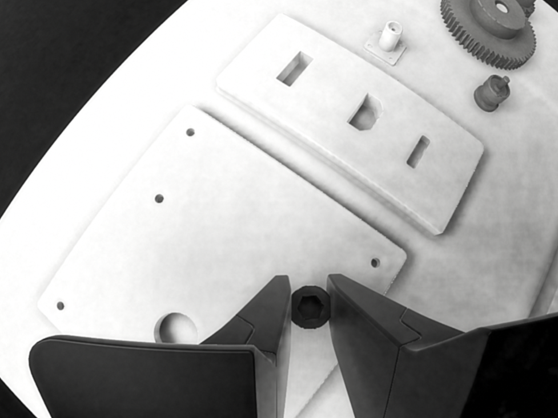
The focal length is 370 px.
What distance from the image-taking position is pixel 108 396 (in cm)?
3.6

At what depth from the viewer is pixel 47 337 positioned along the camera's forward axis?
1.36 inches

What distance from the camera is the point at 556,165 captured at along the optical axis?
0.159 metres

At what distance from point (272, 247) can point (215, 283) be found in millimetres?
25

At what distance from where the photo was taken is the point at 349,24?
170 mm

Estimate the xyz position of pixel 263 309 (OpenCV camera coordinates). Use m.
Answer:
(-0.003, 0.022, 0.078)

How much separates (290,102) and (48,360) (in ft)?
0.441

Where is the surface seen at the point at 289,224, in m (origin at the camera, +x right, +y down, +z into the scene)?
(0.004, 0.006, 0.139)

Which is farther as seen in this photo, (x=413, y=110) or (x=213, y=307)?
(x=413, y=110)

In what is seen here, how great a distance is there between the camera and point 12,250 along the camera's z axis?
13.9 centimetres

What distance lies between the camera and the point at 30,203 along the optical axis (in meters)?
0.144

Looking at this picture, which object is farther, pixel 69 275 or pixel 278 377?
pixel 69 275

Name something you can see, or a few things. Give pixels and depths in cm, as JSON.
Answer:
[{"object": "large grey gear", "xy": [514, 32], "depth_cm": 15.6}]

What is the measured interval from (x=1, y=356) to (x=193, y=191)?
123 millimetres

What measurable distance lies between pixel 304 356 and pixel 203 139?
3.67 inches

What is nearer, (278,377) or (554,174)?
(278,377)

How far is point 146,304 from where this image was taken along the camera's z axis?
0.426 feet

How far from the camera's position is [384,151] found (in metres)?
0.146
